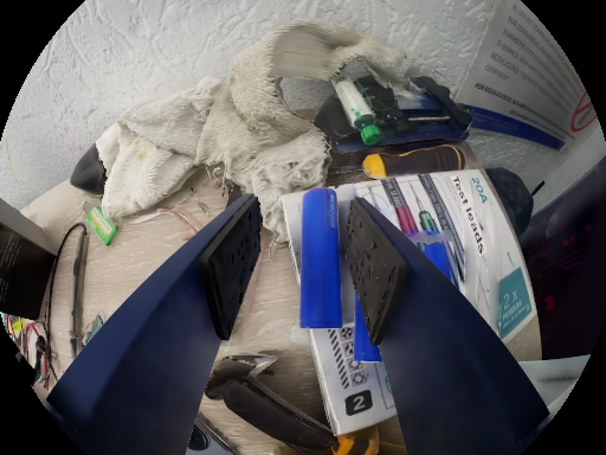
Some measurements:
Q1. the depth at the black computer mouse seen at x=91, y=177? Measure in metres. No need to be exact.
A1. Roughly 0.13 metres

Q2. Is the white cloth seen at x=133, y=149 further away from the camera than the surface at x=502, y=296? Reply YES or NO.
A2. YES

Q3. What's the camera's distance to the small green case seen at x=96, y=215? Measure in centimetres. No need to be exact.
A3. Roughly 14 centimetres

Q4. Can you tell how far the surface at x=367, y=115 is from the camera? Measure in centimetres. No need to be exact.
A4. Roughly 13 centimetres

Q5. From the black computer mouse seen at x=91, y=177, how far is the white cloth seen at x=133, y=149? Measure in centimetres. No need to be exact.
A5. Roughly 6 centimetres

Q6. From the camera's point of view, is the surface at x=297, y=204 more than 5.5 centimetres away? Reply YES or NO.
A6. YES

